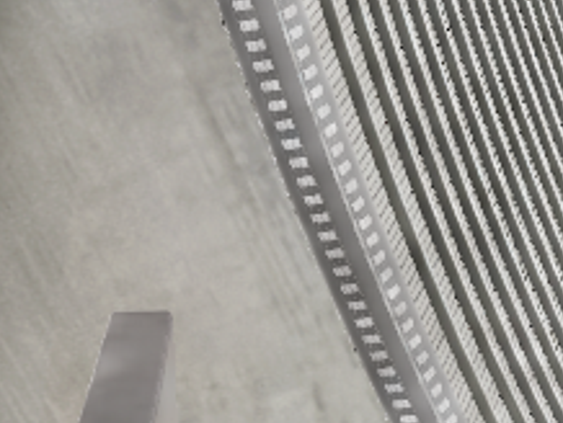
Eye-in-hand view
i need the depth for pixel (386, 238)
approx. 23.1 centimetres
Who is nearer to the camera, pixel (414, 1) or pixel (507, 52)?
pixel (414, 1)
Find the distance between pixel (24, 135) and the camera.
approx. 119.6 centimetres
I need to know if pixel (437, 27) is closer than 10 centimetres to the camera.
no
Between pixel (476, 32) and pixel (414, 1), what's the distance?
approx. 2.7 centimetres
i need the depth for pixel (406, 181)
approx. 24.1 centimetres
